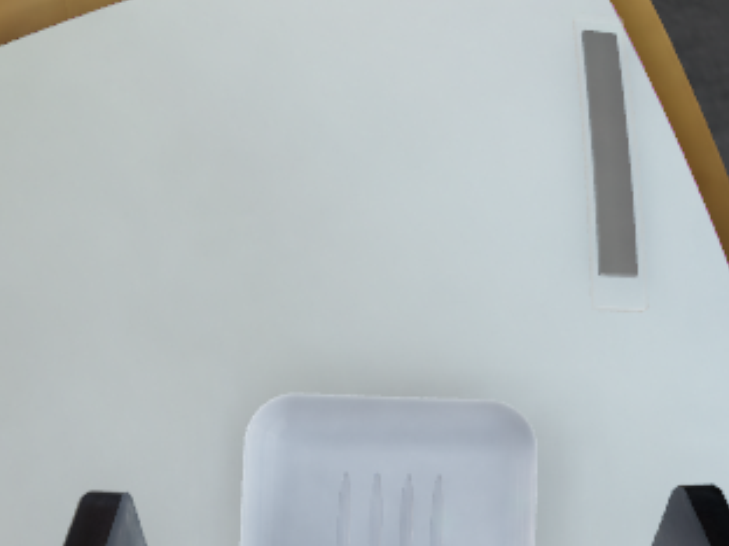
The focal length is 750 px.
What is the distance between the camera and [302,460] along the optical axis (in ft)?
0.38

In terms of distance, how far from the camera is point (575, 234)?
149 millimetres

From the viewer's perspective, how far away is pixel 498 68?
159mm

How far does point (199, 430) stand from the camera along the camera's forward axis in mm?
139

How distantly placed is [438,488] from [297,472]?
0.02 metres

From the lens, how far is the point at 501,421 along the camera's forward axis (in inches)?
4.75

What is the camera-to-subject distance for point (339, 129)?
0.509ft

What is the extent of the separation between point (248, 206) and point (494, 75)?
60 mm

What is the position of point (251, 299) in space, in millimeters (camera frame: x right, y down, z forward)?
(-22, 5, 146)

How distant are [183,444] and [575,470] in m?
0.08

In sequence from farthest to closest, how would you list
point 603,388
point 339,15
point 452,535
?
point 339,15, point 603,388, point 452,535

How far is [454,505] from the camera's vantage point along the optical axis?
115 millimetres

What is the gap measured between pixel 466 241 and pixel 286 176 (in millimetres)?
39

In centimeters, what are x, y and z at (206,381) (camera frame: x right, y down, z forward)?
(-3.1, 2.1, 14.2)

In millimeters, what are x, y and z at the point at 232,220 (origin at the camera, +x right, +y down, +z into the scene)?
(-27, -11, 150)

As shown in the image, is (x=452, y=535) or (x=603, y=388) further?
(x=603, y=388)

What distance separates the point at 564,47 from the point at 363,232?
0.209 ft

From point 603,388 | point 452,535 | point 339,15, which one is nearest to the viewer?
point 452,535

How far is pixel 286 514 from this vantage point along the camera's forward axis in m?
0.12

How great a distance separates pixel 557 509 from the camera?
13.5cm

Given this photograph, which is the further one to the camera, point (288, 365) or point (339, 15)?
point (339, 15)

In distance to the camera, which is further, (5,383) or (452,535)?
(5,383)
